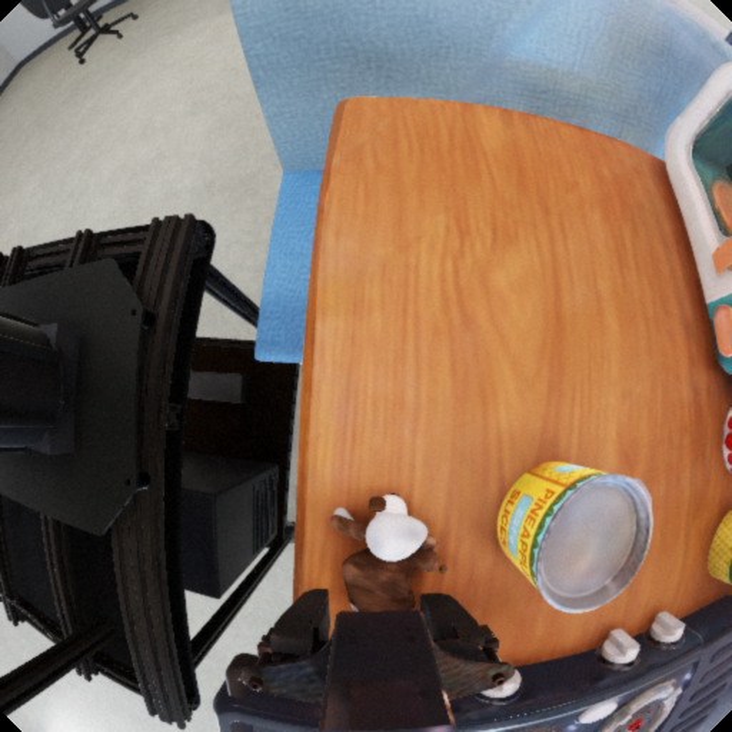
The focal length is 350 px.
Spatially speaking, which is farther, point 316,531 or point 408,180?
point 408,180

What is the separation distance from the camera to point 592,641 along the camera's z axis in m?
0.152

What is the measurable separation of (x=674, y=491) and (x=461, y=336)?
196mm

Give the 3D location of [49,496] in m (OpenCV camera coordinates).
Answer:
(-0.246, 0.102, 0.175)

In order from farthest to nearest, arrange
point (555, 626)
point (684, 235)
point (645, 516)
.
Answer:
point (684, 235), point (555, 626), point (645, 516)

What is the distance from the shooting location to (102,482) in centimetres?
17.6

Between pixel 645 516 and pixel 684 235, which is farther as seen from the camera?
pixel 684 235

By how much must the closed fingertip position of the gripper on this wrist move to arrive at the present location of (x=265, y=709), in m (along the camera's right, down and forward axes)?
(-0.062, 0.066, -0.031)

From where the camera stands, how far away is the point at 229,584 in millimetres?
406

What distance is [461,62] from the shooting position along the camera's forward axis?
240mm

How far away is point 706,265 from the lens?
0.166 meters

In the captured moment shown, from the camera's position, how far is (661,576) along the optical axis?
0.155 m

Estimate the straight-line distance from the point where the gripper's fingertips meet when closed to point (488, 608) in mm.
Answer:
71

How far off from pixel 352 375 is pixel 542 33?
36.0 cm

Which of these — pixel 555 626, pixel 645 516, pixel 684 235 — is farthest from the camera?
pixel 684 235

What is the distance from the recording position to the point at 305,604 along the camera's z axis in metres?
0.134

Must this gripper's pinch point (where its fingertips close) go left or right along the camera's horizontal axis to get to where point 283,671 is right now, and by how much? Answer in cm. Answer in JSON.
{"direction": "left", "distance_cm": 3.5}

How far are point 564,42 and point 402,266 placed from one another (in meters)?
0.304

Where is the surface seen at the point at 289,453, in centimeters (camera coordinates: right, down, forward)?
(-16.1, 18.5, 70.2)

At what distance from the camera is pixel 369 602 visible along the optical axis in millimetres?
151

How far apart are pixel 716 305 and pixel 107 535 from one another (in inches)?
21.20

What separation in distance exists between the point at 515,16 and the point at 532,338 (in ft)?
0.992

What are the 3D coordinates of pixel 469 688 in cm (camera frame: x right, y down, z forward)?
(3.9, 12.2, 8.6)

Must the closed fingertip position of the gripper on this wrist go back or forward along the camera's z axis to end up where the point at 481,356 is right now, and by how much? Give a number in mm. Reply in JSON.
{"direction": "forward", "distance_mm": 32}

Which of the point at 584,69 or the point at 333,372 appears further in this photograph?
the point at 584,69

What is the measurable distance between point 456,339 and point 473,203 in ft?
0.298

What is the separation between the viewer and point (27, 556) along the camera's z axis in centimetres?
22.3
